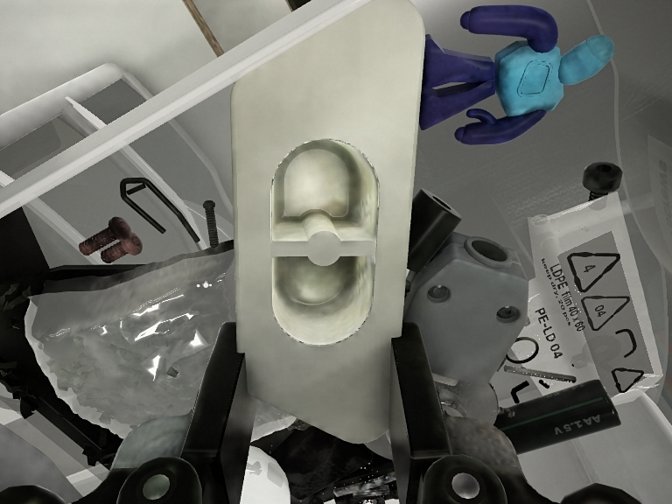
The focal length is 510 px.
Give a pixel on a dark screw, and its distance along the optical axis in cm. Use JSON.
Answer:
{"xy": [592, 178], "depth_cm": 11.8}

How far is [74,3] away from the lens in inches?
8.18

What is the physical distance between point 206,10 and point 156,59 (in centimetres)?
30.3

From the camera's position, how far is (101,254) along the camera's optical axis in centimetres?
12.9

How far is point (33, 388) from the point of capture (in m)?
0.151

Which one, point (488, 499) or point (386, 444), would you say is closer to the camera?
point (488, 499)

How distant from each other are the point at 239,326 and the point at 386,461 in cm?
9.9

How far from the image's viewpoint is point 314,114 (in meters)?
0.093

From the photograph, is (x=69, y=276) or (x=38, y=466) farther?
(x=69, y=276)

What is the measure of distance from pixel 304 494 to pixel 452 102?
13.5 cm

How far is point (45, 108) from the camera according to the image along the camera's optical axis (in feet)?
0.538

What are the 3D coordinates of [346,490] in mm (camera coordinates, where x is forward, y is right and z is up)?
(163, 3, -77)

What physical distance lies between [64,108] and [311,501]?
16.1cm

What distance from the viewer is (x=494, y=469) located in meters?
0.085

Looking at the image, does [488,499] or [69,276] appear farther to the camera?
[69,276]

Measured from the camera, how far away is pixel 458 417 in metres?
0.094

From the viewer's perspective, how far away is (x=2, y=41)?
0.707 ft

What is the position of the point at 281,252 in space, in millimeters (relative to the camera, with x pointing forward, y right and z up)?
(100, -11, 0)

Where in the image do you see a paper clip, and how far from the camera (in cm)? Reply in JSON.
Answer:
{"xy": [122, 190], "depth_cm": 12.2}
